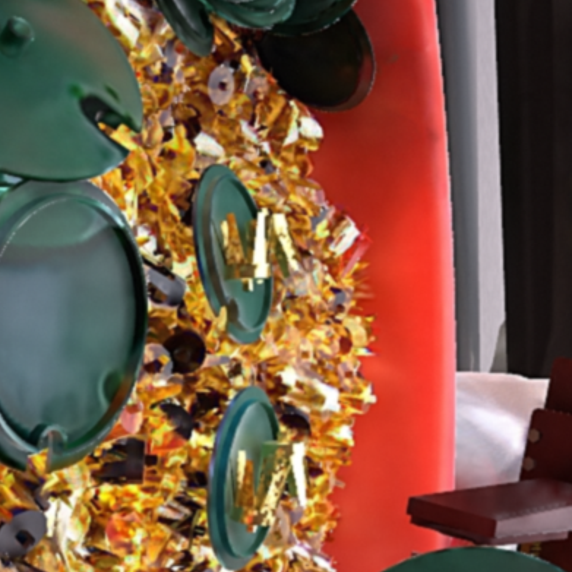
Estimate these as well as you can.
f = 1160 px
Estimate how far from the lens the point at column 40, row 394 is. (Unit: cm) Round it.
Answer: 30 cm
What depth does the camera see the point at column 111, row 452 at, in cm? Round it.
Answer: 43 cm
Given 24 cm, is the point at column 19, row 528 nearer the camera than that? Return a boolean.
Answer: false
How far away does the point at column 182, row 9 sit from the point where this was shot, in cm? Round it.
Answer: 51 cm
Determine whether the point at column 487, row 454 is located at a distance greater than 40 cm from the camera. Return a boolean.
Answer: true
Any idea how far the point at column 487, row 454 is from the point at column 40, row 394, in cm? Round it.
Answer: 48 cm
